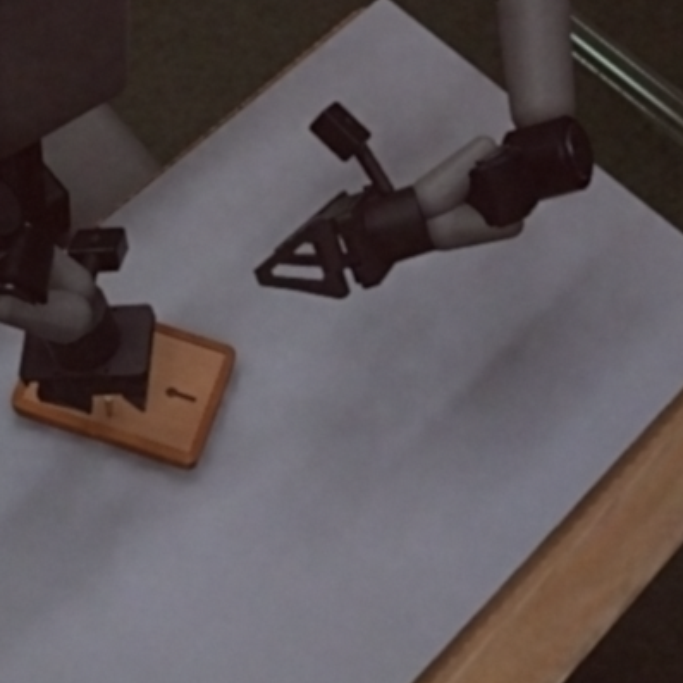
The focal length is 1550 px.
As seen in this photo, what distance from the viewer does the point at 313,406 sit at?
1.396m

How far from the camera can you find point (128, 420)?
134.4 centimetres

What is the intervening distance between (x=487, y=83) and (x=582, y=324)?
283 millimetres

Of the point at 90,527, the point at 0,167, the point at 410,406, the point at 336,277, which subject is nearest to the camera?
the point at 336,277

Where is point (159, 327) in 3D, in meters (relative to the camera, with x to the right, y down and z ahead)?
(-0.164, -0.012, 1.388)

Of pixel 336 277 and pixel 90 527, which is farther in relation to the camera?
pixel 90 527

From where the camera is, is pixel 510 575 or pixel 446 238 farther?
pixel 510 575

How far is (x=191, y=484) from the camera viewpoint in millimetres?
1347

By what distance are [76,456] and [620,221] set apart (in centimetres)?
58.0

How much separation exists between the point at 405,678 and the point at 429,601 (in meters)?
0.071

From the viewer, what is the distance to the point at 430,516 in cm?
136.3

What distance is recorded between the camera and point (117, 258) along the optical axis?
123.0 cm

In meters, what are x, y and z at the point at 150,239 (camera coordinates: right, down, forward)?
(-0.179, -0.095, 1.452)

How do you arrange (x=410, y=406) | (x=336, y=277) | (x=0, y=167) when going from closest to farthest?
(x=336, y=277)
(x=410, y=406)
(x=0, y=167)

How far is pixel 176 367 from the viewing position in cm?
137.3

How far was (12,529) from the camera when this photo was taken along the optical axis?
51.47 inches

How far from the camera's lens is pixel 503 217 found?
1.231m

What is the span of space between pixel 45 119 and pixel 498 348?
1.572 ft

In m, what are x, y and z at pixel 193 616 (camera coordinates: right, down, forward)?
(-0.124, 0.230, 1.294)

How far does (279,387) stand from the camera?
1400 millimetres

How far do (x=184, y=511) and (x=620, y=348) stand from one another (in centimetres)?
44.0

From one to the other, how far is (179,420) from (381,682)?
282 mm

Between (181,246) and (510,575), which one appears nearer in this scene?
(510,575)
